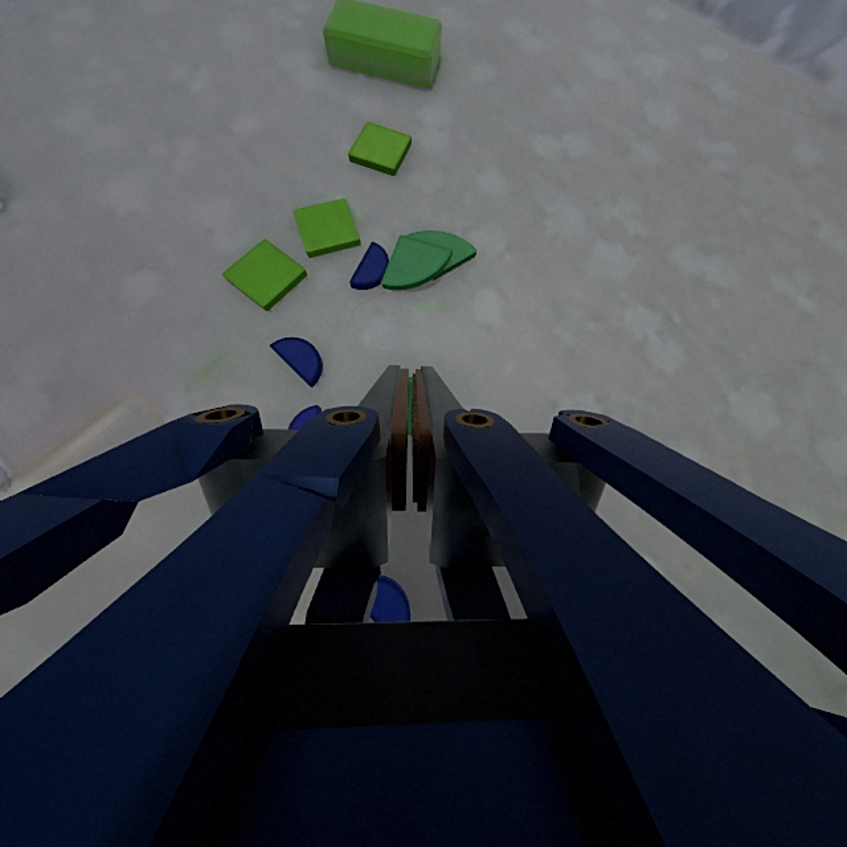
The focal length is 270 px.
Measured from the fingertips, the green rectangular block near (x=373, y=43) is 0.201m away.
